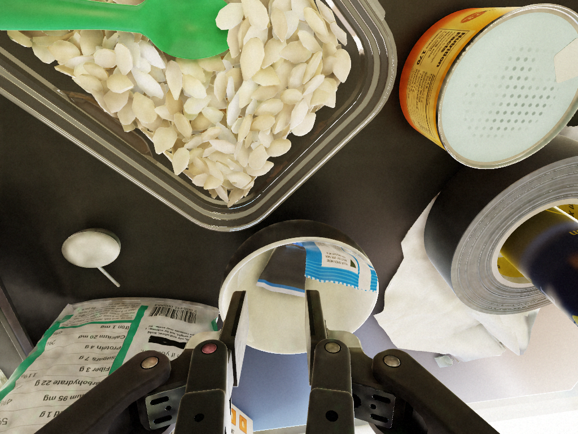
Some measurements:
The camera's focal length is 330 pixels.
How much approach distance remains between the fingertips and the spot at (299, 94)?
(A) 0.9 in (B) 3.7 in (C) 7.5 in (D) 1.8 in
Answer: D
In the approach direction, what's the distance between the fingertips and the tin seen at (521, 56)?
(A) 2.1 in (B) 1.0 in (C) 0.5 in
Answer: A
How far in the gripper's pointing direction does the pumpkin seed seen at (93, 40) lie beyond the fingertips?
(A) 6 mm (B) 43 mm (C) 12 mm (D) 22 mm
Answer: B
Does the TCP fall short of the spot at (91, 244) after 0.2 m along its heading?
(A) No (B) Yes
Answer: A
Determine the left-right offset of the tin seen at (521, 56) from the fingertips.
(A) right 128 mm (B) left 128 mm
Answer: A
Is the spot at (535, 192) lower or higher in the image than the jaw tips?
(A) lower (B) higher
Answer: B
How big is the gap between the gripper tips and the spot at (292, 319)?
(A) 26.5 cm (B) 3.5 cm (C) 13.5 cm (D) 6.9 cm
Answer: C
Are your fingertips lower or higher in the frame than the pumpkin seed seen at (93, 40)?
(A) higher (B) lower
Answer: B
